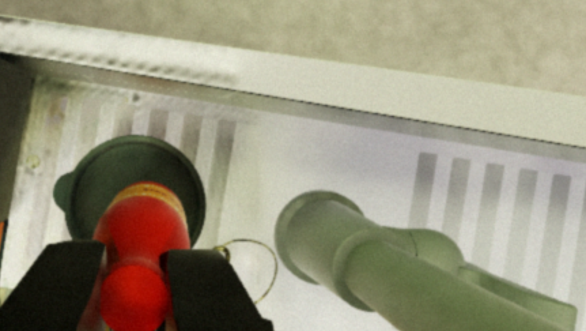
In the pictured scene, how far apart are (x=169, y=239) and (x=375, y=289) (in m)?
0.087

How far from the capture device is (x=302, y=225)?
0.293 metres

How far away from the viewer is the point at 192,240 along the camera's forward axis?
24.7 centimetres

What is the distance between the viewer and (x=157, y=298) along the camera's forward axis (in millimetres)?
130

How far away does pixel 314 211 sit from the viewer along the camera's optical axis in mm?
295

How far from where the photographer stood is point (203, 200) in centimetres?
24.7

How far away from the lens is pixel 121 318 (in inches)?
5.05

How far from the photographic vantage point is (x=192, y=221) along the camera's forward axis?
0.829ft

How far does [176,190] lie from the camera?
9.84 inches

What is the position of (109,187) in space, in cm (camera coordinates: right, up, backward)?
(-8.2, -1.1, -24.2)

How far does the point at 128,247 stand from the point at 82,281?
31 mm

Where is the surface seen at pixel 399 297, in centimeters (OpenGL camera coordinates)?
(3.0, -4.2, -20.1)

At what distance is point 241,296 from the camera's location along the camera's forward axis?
125 mm

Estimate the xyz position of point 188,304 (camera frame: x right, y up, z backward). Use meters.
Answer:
(-0.023, -0.029, -0.119)
